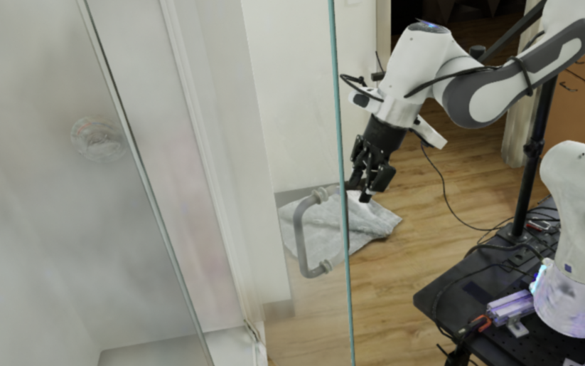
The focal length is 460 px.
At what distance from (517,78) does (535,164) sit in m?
0.510

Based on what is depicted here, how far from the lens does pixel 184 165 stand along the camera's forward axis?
1593 mm

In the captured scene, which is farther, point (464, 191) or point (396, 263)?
point (464, 191)

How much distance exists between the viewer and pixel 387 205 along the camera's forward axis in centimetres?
267.1

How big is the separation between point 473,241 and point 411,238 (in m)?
0.297

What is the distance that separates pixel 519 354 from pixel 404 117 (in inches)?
23.73

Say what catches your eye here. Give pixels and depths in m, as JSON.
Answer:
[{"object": "shower door", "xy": [282, 164], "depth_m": 1.025}]

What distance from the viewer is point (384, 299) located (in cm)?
213.6

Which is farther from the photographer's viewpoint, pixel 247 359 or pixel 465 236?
pixel 465 236

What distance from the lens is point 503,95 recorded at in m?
0.754

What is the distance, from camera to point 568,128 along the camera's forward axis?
239.6 centimetres

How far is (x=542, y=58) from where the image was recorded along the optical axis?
2.457 feet

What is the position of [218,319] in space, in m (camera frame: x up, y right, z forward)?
(-0.603, -0.329, 2.063)

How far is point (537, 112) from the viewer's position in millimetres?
1109

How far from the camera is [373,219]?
255.7 cm

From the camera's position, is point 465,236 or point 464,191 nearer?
point 465,236

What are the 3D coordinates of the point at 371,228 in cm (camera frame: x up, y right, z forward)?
(-23.6, 41.2, 244.8)

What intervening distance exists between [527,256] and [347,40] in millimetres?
1369
